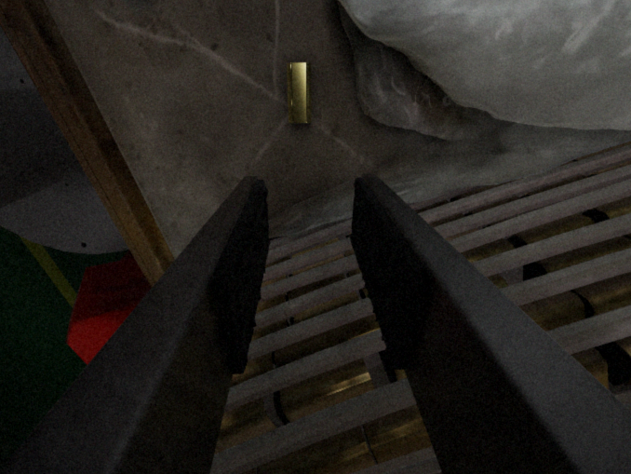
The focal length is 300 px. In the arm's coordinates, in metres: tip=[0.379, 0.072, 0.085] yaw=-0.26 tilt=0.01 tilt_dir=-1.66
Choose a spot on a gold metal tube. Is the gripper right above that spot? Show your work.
Gold metal tube: at (298, 80)
Spot straight below the gripper: (303, 136)
Offset right in the image ~ -0.003 m
Offset up in the image ~ 0.039 m
Image right, in the arm's axes = (cos(yaw), sin(yaw)) = (cos(-0.26), sin(-0.26)) = (0.966, -0.257)
Image up, in the arm's axes = (-sin(yaw), cos(yaw)) = (0.257, 0.966)
Move = offset right * image right + offset up * image up = -0.003 * (0.966, -0.257) + 0.039 * (0.257, 0.966) = (0.007, 0.038) m
Goal = tip + move = (0.379, 0.072) + (0.007, 0.038) = (0.386, 0.110) m
Distance to move = sqrt(0.007**2 + 0.038**2) = 0.039 m
Lined up (within 0.02 m)? 0.039 >= 0.02, so no
